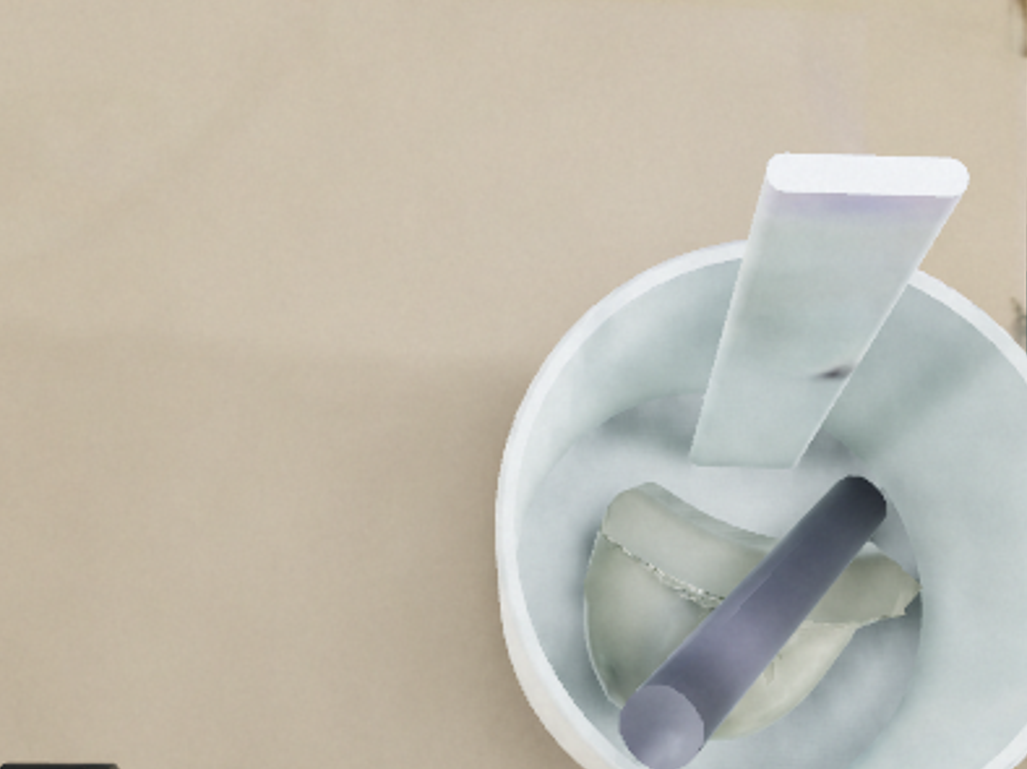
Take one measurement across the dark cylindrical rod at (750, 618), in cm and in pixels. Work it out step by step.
Physical span ≈ 1.1 cm
Edge pixels: (724, 597), (784, 645)
Span in the image = √((784 - 724)² + (645 - 597)²) = 77 px
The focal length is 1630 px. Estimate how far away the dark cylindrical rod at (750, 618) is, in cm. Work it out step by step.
Depth = focal length × physical span / span in the image = 1630 × 1.1 / 77 = 23.3 cm
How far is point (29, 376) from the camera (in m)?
0.31
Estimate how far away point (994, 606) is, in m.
0.26
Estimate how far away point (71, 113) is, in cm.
32.3
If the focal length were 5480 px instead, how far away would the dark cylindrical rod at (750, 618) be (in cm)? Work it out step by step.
Depth = focal length × physical span / span in the image = 5480 × 1.1 / 77 = 78.3 cm
